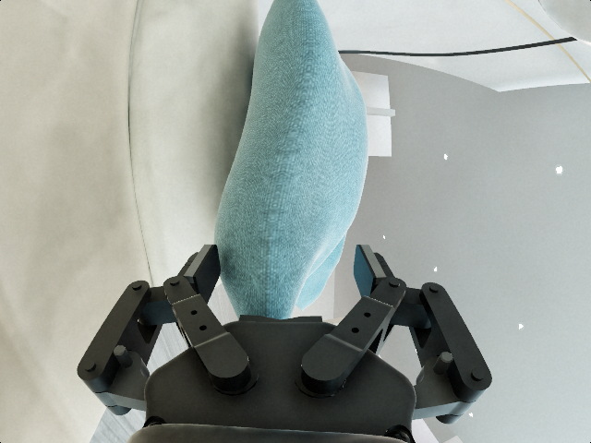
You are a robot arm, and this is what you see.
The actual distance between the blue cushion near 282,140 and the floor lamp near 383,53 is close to 1251 mm.
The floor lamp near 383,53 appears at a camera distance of 1016 mm.
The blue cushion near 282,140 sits 151 mm from the camera.
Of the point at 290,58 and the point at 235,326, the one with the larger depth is the point at 290,58.
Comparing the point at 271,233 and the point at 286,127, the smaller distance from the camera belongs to the point at 271,233.
